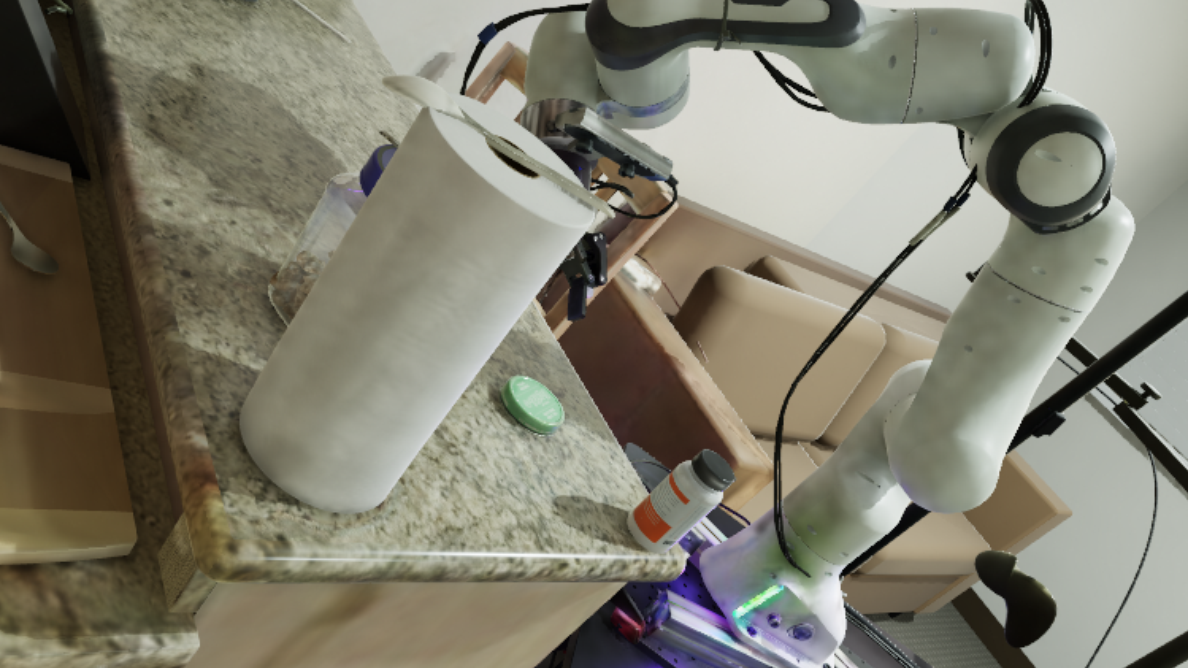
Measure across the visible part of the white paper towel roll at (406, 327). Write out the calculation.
Real size ≈ 12.6 cm
Opposite edges: (321, 273), (477, 373)
Size in the image = √((477 − 321)² + (373 − 273)²) = 185 px
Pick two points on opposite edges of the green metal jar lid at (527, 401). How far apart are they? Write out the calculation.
Real size ≈ 7.0 cm
Opposite edges: (507, 381), (557, 431)
Size in the image = √((557 − 507)² + (431 − 381)²) = 71 px
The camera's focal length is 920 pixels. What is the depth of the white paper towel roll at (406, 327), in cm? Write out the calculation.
Depth = focal length × real size ÷ size in the image = 920 × 12.6 ÷ 185 = 62.7 cm
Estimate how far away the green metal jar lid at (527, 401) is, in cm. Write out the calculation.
Depth = focal length × real size ÷ size in the image = 920 × 7.0 ÷ 71 = 90.7 cm
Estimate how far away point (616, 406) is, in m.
2.074
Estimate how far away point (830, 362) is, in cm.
243.6
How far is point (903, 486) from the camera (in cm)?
100.0
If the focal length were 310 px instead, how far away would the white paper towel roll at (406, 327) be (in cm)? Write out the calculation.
Depth = focal length × real size ÷ size in the image = 310 × 12.6 ÷ 185 = 21.1 cm
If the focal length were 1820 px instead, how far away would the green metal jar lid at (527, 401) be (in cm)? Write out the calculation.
Depth = focal length × real size ÷ size in the image = 1820 × 7.0 ÷ 71 = 179.4 cm
